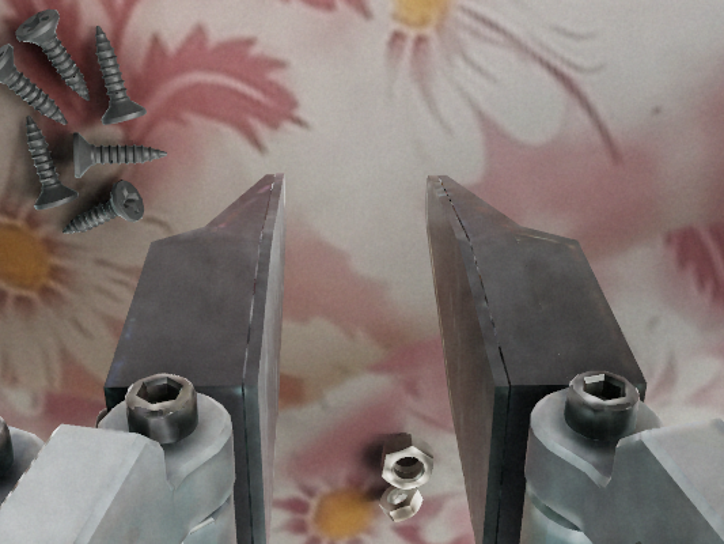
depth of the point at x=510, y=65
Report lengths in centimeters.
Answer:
17.9
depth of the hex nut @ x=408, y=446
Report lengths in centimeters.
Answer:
21.1
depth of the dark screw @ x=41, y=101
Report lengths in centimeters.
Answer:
17.5
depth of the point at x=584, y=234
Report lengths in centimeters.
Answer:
19.5
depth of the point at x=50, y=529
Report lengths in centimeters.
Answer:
5.5
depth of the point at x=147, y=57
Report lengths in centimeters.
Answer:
17.6
